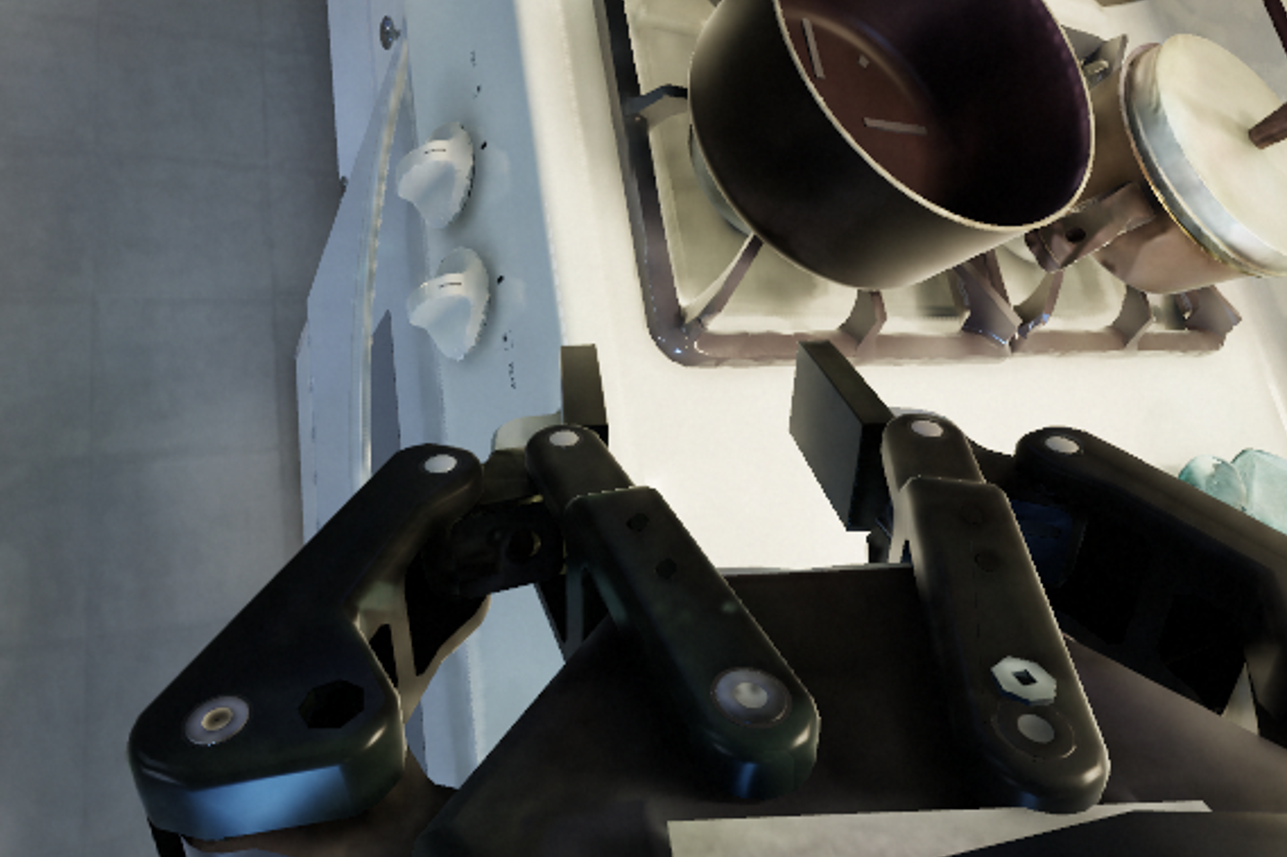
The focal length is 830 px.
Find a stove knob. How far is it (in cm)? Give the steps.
Pixel: (442, 177)
Edges: (417, 149), (468, 196)
Apparent size = sqrt((468 - 417)**2 + (196 - 149)**2) = 69 px
Real size ~ 3.5 cm
Depth = focal length * real size / apparent size = 830 * 3.5 / 69 = 42.1 cm
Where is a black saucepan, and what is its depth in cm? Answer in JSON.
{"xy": [804, 195], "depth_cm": 35.6}
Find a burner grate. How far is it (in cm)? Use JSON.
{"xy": [871, 347], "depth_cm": 42.7}
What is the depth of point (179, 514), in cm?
109.5
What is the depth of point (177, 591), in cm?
106.7
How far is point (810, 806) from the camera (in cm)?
7.1
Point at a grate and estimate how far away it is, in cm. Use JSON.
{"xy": [1206, 301], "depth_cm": 56.2}
